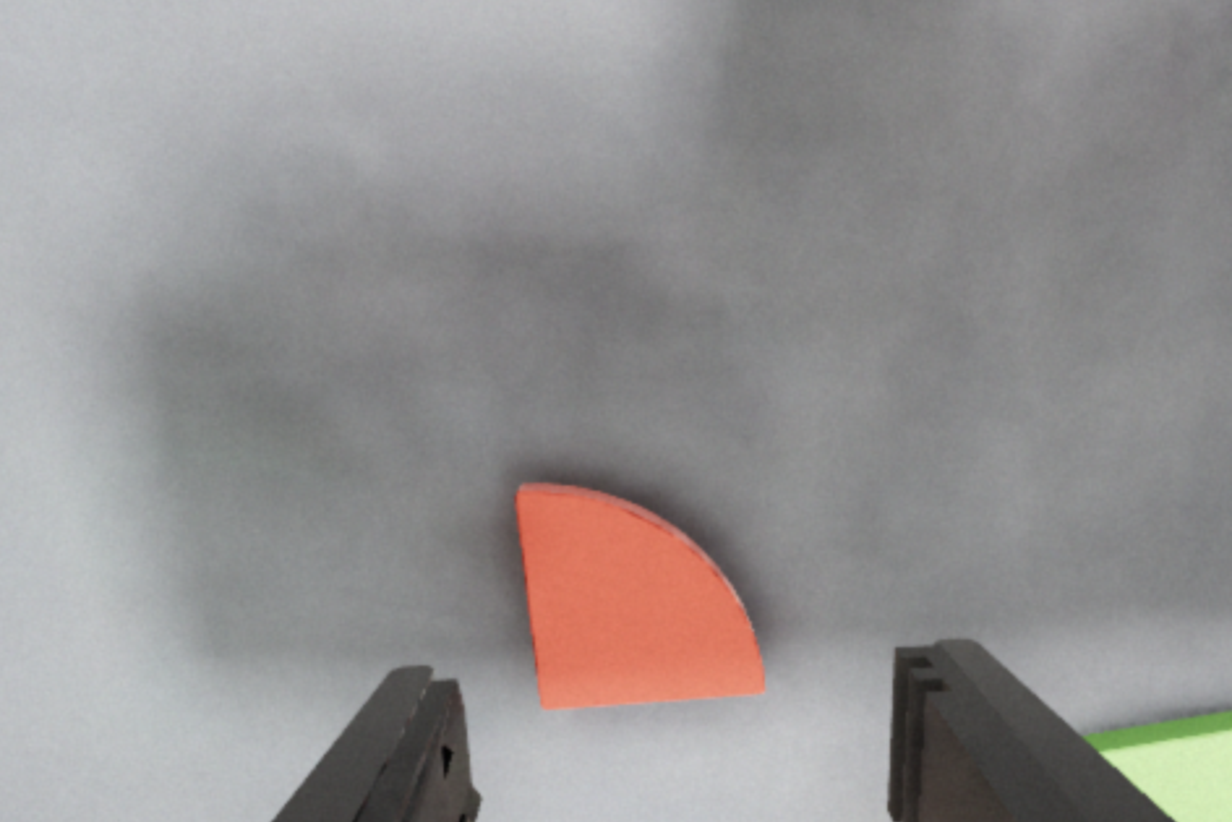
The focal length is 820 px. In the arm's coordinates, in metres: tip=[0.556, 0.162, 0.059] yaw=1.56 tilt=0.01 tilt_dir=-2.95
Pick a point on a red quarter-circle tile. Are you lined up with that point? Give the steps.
Red quarter-circle tile: at (674, 622)
Going straight down, the gripper lands at: (678, 637)
Offset right in the image ≈ 0.000 m
Offset up in the image ≈ 0.002 m
Image right, in the arm's axes = (cos(yaw), sin(yaw)) = (cos(1.56), sin(1.56)) = (0.011, 1.000)
Image up, in the arm's axes = (-sin(yaw), cos(yaw)) = (-1.000, 0.011)
Move = offset right × image right + offset up × image up = 0.000 × (0.011, 1.000) + 0.002 × (-1.000, 0.011) = (-0.002, 0.000) m
Goal = tip + move = (0.556, 0.162) + (-0.002, 0.000) = (0.554, 0.162) m
Length of the move = √((-0.002)² + 0.000²) = 0.002 m
Lined up (within 0.02 m)? 0.002 < 0.02, so yes
